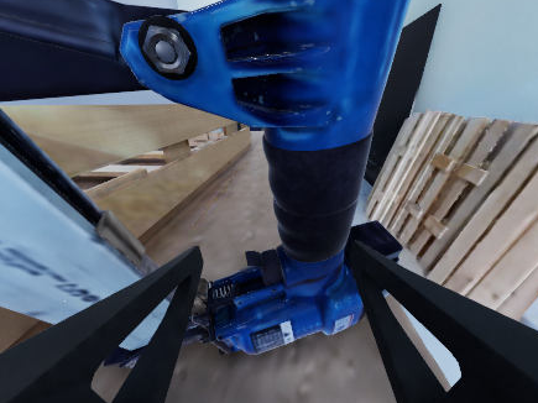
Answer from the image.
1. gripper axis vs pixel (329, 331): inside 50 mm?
No.
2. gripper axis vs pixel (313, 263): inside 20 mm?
No.
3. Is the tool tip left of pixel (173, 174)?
No.
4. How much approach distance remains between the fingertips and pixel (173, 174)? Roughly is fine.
Roughly 11 in ahead of the tips.
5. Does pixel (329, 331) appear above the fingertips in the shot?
No.
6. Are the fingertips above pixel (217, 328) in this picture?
Yes.
